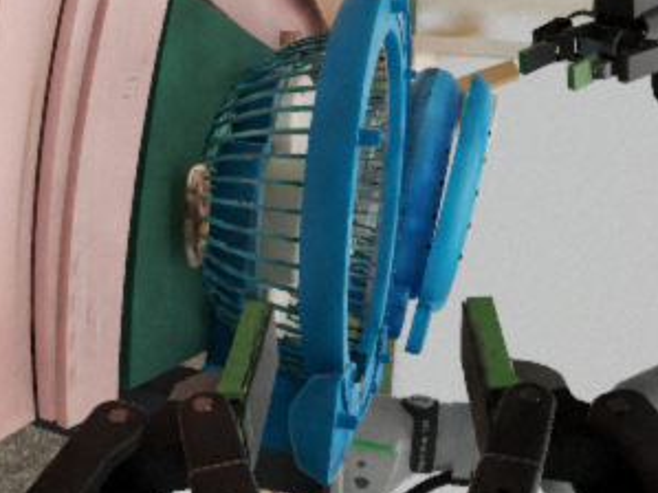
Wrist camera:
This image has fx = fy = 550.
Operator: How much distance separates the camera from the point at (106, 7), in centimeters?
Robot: Maybe 21.9 cm.
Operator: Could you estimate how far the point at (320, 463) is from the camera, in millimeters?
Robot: Its depth is about 238 mm.
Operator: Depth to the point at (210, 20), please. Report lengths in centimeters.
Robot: I'd estimate 30.3 cm.
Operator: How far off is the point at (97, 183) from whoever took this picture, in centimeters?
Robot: Maybe 23.4 cm.
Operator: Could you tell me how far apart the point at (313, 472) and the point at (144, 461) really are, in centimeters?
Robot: Roughly 14.4 cm.
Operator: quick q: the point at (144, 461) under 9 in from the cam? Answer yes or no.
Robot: Yes
